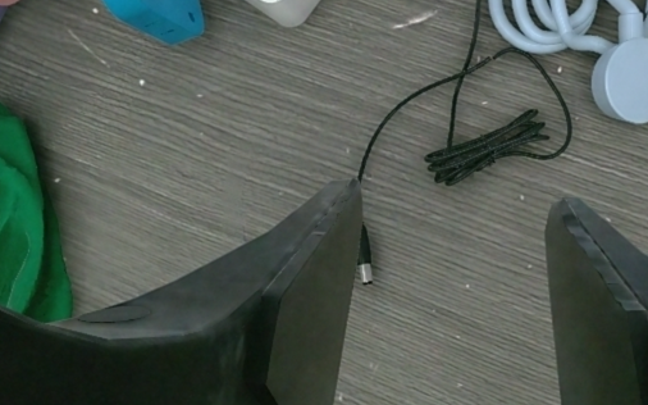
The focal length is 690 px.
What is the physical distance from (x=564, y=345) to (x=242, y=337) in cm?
6.8

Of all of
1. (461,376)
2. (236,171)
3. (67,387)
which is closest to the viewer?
(67,387)

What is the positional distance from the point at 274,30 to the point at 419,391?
0.213 m

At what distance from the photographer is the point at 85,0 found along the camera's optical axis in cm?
44.0

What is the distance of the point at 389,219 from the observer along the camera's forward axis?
36.3cm

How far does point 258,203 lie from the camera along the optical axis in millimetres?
387

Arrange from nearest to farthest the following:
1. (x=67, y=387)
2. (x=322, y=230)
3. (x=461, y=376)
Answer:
(x=67, y=387), (x=322, y=230), (x=461, y=376)

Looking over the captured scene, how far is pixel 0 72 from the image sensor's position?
1.469ft

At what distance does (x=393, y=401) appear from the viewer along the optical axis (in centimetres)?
34.8

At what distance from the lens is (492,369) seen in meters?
0.336

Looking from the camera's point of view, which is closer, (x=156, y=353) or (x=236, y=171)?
(x=156, y=353)

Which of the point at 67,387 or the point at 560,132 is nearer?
the point at 67,387

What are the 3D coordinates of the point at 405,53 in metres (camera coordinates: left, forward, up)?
(-0.045, 0.376, 0.081)

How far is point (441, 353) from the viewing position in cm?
34.5

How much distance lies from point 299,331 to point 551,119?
28.4 cm

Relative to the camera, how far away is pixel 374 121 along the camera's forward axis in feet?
1.230

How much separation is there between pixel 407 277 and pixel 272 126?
113 millimetres

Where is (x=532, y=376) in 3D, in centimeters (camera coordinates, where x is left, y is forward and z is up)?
(-10.2, 32.9, -8.6)

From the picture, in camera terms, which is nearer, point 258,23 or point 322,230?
point 322,230

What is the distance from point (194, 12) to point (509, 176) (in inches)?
7.42

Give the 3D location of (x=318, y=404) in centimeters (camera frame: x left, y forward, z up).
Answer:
(0.1, 11.6, -3.3)

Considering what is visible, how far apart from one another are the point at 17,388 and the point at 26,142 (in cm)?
39.9

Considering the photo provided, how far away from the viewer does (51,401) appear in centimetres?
4.5
